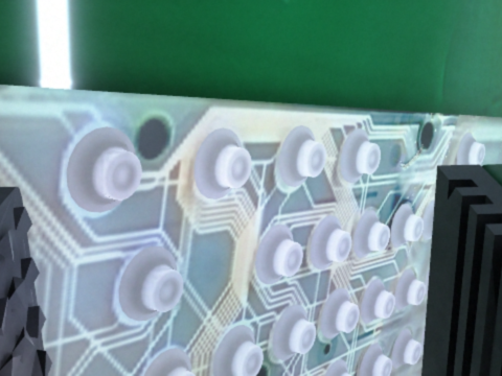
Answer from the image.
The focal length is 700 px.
**For this frame, decide whether the end effector is aligned with pixel 428,240 to within 3 cm.**
No.

**For this frame, decide whether the end effector is aligned with pixel 162,362 to within 2 cm.**
No.

**How far forward along the gripper's pointing direction does pixel 162,362 sit relative to the gripper's fingertips? A rough figure will do.**
Around 4 cm.

